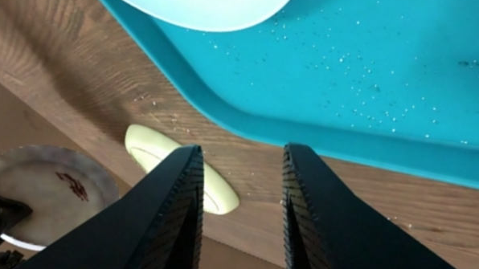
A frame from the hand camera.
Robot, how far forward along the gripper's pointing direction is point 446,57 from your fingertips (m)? 0.070
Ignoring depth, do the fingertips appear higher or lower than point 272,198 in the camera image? higher
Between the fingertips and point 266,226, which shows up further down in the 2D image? point 266,226
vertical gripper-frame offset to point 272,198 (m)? down by 0.276
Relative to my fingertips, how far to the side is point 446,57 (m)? right by 0.082
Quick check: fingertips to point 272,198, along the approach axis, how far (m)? 0.247
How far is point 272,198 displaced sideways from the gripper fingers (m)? right by 0.024
